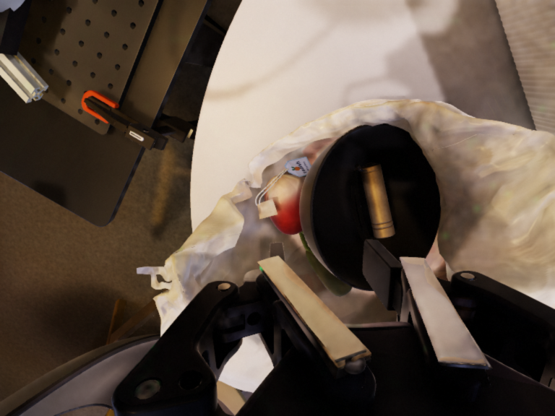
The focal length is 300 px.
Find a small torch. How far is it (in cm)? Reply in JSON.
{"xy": [371, 179], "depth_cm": 34.5}
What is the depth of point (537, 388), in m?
0.074
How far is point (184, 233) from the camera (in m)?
1.303
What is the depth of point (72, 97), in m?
0.394
